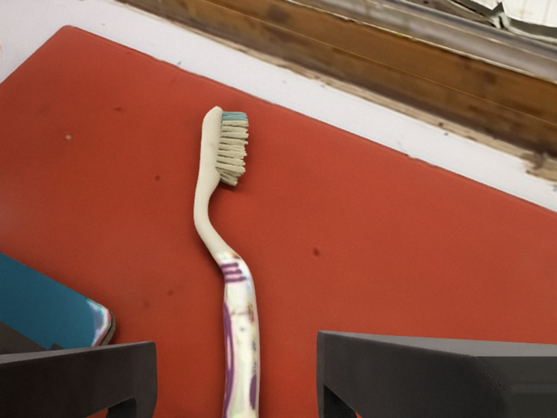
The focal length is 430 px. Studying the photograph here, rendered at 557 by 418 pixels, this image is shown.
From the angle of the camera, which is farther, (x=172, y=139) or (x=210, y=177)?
(x=172, y=139)

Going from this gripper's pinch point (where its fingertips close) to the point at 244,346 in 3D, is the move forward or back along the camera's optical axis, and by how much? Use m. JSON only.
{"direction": "forward", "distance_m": 0.029}

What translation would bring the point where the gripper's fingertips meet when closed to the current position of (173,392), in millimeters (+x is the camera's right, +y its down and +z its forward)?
(-23, 20, 34)

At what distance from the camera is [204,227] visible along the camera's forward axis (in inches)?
5.78

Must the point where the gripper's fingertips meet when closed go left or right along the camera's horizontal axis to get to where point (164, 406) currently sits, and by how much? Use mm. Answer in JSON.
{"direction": "left", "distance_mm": 25}

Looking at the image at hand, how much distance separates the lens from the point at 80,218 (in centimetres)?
16.2

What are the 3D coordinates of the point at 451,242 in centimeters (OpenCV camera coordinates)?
(6.3, 1.2, 15.9)

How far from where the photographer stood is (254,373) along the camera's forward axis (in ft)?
0.416

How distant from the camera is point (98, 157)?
17.5cm

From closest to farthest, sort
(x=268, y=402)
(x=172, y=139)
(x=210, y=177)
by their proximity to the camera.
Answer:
(x=268, y=402) < (x=210, y=177) < (x=172, y=139)

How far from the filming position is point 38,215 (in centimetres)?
16.3

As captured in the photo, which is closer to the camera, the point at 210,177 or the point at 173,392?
the point at 173,392

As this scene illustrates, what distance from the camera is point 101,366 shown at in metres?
0.071

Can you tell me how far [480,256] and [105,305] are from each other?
5.21 inches

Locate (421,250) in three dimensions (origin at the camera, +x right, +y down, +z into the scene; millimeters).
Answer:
(52, 15, 157)

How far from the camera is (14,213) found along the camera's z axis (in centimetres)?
16.3

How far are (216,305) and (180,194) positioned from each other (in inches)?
1.83

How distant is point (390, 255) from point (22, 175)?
0.145 m

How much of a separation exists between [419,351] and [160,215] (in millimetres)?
140

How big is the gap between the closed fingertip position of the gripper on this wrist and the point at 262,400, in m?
0.040

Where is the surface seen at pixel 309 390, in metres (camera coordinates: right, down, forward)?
(0.010, 0.056, 0.135)

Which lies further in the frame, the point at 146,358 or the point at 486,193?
the point at 486,193

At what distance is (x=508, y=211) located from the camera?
0.542ft

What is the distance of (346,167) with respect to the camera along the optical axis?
0.174 meters

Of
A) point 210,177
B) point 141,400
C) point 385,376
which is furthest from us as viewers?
point 210,177

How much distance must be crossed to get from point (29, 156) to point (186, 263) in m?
0.082
